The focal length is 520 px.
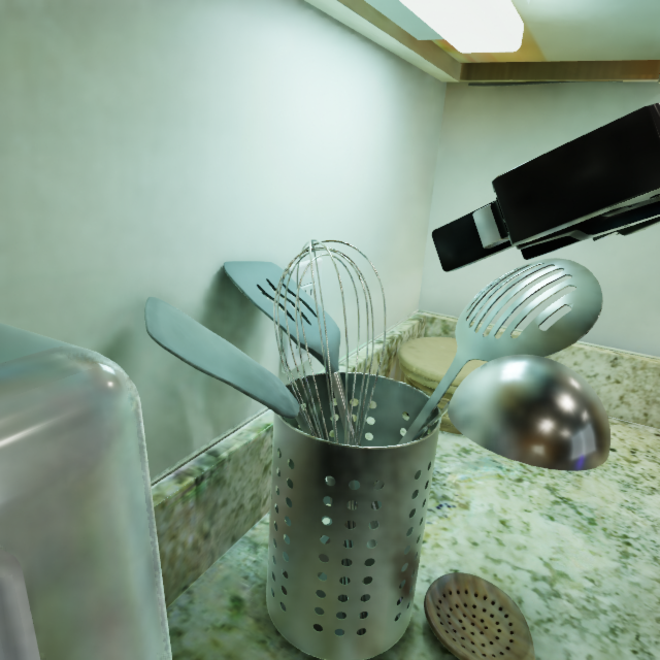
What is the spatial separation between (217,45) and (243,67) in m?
0.032

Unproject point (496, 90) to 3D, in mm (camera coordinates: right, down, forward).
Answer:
(252, -362, 786)

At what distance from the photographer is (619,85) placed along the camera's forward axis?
71.2 cm

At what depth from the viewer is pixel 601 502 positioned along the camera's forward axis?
1.923ft

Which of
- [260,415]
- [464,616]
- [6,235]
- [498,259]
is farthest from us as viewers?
[498,259]

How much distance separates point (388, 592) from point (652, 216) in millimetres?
288

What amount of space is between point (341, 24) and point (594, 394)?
420 millimetres

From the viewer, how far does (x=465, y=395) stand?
0.296 meters

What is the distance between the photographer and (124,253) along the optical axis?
0.330 meters

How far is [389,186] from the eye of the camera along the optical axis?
0.695 m

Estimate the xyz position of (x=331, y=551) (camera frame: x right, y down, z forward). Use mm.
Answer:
(1, 146, 343)

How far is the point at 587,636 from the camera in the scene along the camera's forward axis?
0.412 meters

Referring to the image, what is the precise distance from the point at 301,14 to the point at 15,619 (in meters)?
0.469

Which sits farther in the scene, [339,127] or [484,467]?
[484,467]

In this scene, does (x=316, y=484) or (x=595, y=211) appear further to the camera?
(x=316, y=484)

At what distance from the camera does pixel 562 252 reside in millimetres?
796

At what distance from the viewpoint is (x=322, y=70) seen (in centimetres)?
49.1
